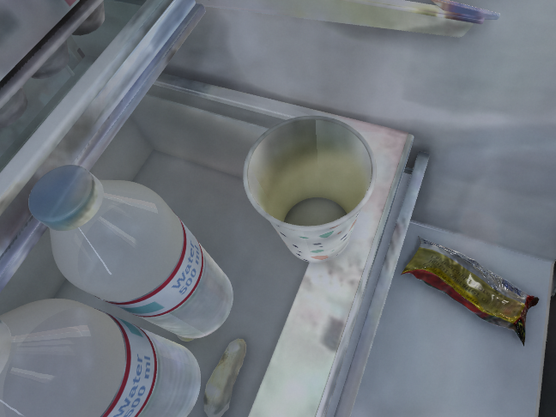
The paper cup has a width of 3.5 in.
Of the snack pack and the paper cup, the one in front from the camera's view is the paper cup.
